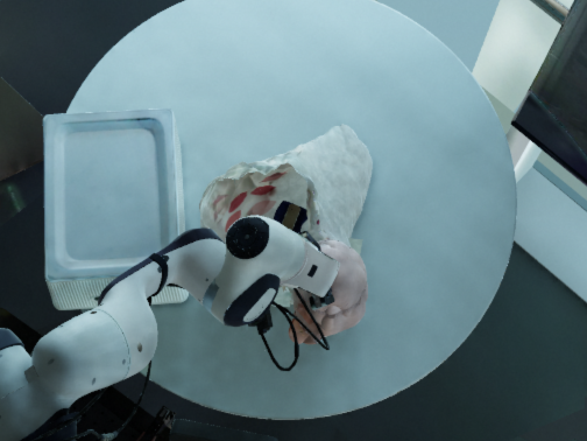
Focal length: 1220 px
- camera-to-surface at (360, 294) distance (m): 2.19
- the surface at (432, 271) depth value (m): 2.56
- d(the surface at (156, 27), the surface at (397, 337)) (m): 0.88
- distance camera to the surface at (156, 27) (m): 2.73
